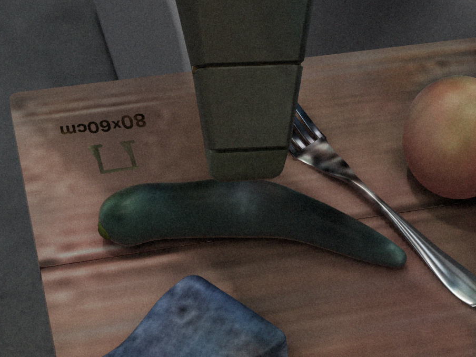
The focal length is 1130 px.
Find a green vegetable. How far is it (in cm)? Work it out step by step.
Pixel: (246, 215)
Endpoints: (101, 205), (370, 227)
Size in pixels = √((370 − 101)² + (227 − 205)²) = 270 px
Real size ≈ 15.7 cm
Distance from the camera = focal length × real size / size in pixels = 1130 × 15.7 / 270 = 65.7 cm
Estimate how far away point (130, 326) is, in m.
0.626
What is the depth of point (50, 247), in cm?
66.2
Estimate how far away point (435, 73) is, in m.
0.790
